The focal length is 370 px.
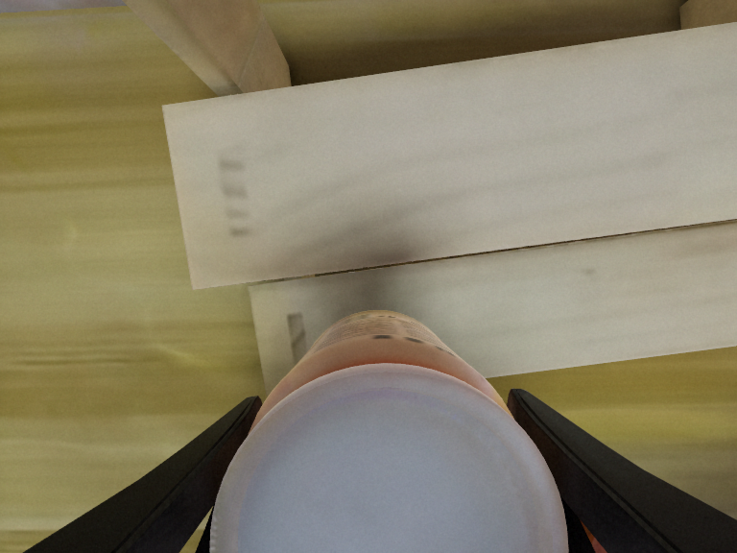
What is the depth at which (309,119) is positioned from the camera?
13.4 centimetres

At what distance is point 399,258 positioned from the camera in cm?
13.5

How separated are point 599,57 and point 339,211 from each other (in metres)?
0.106

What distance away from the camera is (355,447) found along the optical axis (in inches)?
2.49

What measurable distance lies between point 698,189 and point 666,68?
44mm

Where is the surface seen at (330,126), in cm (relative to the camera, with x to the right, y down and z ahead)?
(-1.4, -5.5, 13.4)

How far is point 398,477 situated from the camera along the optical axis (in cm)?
6.3

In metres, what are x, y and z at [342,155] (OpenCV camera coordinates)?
(-0.010, -0.044, 0.134)

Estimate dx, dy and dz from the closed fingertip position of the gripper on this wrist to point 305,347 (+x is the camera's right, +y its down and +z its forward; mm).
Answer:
(-37, 3, 106)

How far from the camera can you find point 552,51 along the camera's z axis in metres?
0.130

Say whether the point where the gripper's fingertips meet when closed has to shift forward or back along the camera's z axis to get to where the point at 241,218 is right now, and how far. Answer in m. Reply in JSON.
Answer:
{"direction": "forward", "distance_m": 0.043}

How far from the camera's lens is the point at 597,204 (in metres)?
0.132

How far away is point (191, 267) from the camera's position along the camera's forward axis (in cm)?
13.8

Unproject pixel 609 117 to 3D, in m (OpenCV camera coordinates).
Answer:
(0.085, -0.056, 0.130)

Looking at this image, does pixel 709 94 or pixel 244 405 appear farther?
pixel 709 94

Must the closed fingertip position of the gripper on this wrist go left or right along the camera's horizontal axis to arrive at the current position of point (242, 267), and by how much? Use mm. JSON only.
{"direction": "left", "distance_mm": 50}

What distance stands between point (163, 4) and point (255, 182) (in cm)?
5.6

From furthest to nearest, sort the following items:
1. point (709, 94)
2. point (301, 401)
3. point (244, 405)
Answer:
point (709, 94)
point (244, 405)
point (301, 401)

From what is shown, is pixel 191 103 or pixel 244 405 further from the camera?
pixel 191 103

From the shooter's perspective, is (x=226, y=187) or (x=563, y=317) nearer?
(x=226, y=187)

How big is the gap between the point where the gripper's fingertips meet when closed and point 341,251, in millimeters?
63

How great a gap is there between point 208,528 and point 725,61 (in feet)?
0.686

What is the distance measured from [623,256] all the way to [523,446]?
173mm

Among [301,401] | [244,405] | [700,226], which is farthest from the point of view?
[700,226]

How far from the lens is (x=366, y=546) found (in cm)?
6.3

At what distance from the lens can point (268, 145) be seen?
135 millimetres

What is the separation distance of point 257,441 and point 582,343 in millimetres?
187
